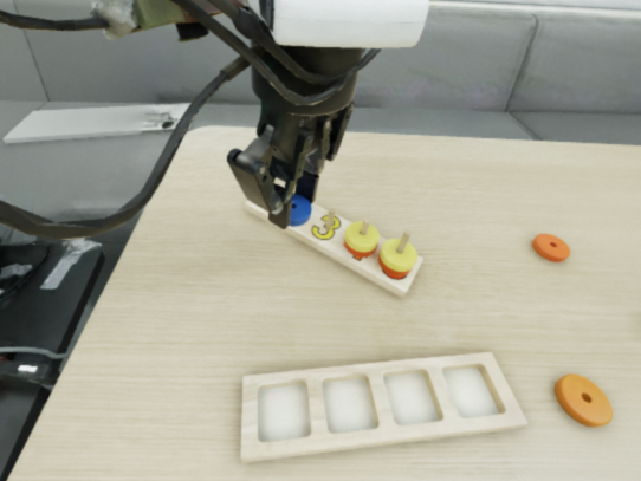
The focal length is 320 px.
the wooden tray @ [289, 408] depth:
251 mm.
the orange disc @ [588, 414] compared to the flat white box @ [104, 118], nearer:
The orange disc.
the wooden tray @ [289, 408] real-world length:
214 mm.
